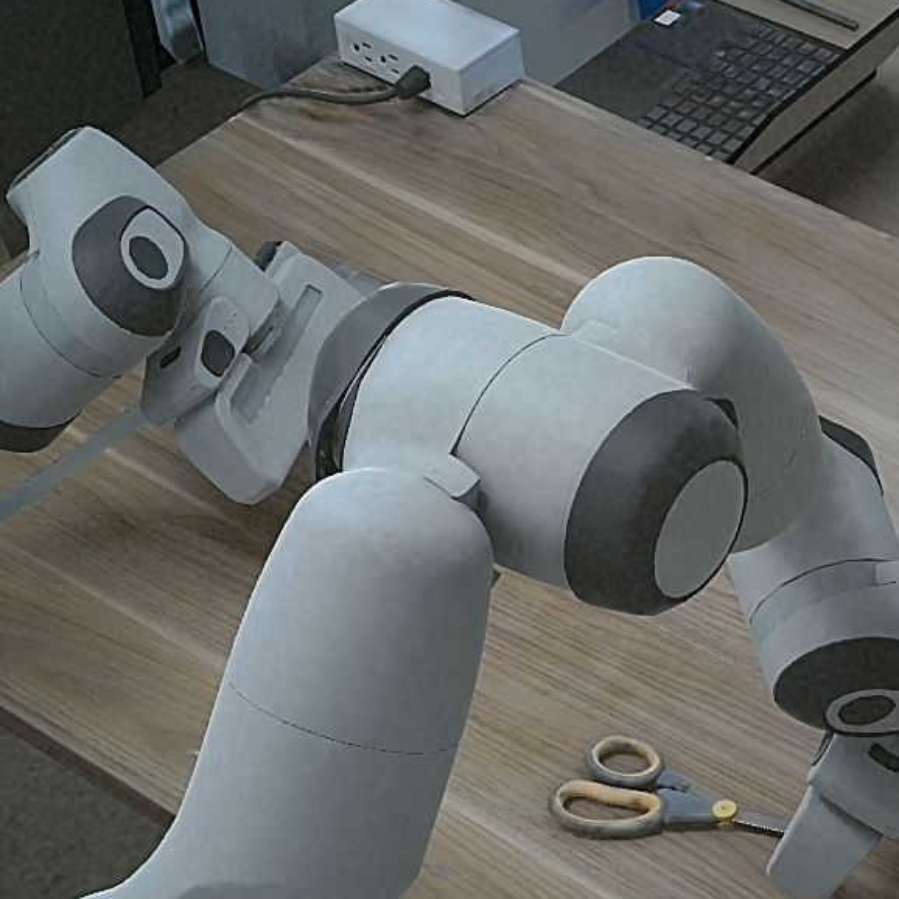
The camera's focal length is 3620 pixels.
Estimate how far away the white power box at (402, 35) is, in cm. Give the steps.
Real span ~ 15.2 cm
Edge pixels: (342, 9), (512, 83)
Span in pixels = sqrt((512 - 342)**2 + (83 - 9)**2) = 185 px
Depth = focal length * real span / span in pixels = 3620 * 15.2 / 185 = 297.4 cm
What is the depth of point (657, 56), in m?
3.144
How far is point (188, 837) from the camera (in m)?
1.618
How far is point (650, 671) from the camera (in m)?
2.358
